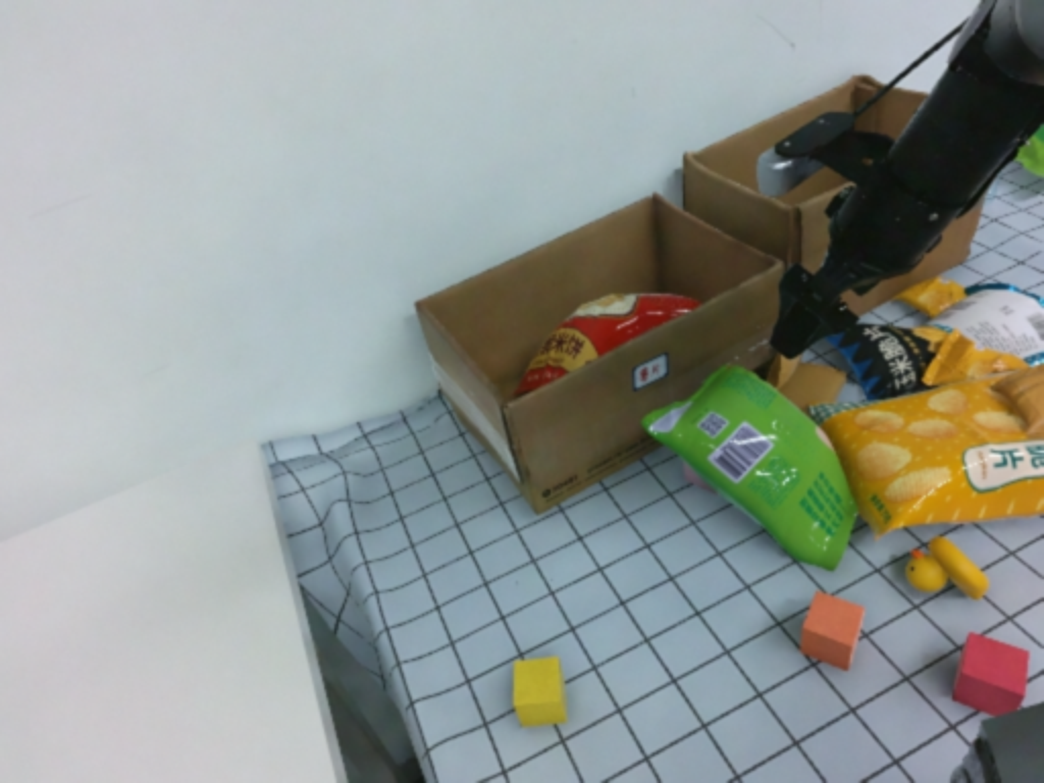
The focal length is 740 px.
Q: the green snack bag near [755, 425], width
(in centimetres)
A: 10
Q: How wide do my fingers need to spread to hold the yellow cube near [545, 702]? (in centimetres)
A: 4
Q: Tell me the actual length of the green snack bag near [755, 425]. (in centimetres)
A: 17
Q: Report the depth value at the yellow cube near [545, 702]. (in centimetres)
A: 53
